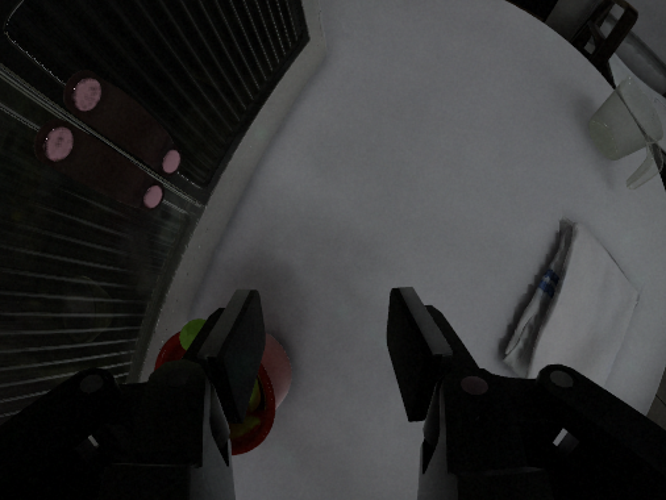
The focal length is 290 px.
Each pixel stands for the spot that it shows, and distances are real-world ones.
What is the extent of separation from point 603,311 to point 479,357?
148mm

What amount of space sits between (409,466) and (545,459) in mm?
235

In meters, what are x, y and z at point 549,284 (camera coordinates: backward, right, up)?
(-0.216, 0.200, -0.032)

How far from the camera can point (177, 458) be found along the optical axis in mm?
29

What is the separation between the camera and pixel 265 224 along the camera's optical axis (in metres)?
0.259

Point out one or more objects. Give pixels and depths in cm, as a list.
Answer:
- clear measuring cup (624, 115): 17.4 cm
- white folded cloth (578, 304): 20.0 cm

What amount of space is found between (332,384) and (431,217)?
0.558 ft

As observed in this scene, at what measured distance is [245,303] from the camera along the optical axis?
0.244 ft

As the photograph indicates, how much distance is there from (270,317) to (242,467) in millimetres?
163

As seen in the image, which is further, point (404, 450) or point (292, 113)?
point (292, 113)

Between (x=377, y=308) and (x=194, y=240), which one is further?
(x=377, y=308)

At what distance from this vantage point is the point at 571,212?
0.777 ft

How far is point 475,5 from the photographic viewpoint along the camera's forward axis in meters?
0.294

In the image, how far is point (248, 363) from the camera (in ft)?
0.226

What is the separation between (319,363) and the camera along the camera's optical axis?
9.27 inches

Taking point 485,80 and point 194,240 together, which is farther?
point 485,80

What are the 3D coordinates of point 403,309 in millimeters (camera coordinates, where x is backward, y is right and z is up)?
(-72, 18, -15)

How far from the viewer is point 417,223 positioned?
248 millimetres
